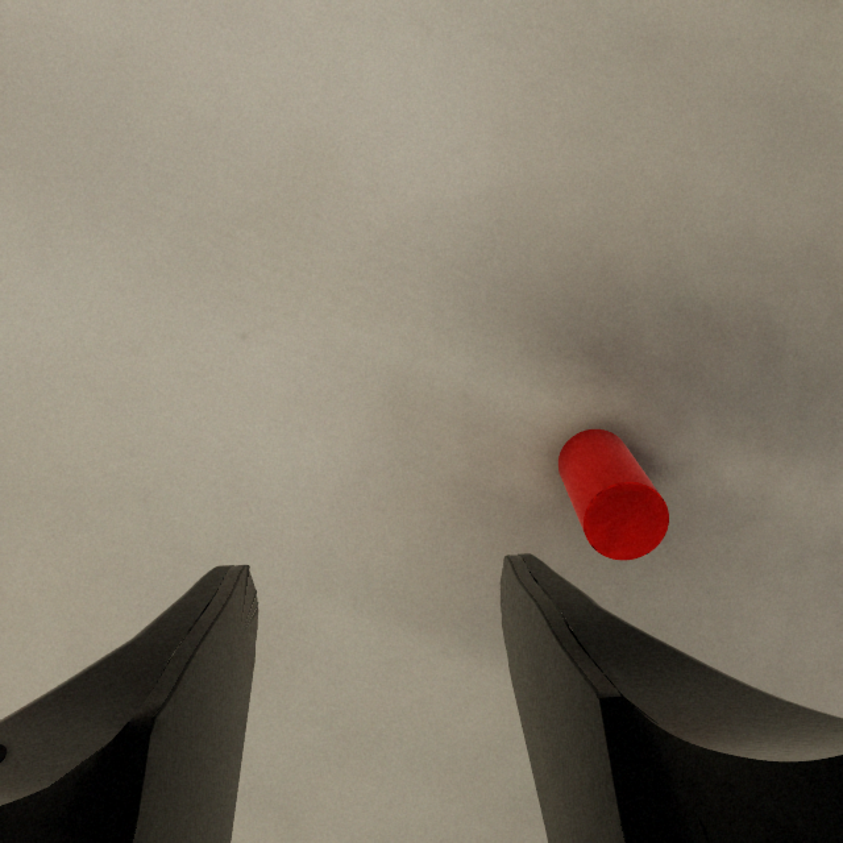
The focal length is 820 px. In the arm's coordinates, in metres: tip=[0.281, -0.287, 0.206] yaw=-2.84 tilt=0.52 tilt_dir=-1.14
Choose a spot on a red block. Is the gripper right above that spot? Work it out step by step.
Red block: pixel (611, 474)
Going straight down, the gripper lands at: (401, 372)
Offset right in the image ≈ 0.062 m
Offset up in the image ≈ -0.022 m
Image right, in the arm's axes = (cos(yaw), sin(yaw)) = (cos(-2.84), sin(-2.84)) = (-0.955, -0.297)
Image up, in the arm's axes = (-sin(yaw), cos(yaw)) = (0.297, -0.955)
Move = offset right × image right + offset up × image up = 0.062 × (-0.955, -0.297) + (-0.022) × (0.297, -0.955) = (-0.066, 0.003) m
New position = tip + move = (0.281, -0.287) + (-0.066, 0.003) = (0.215, -0.284) m
Distance to move = √((-0.066)² + 0.003²) = 0.066 m
Lined up (within 0.02 m)? 0.066 ≥ 0.02, so no
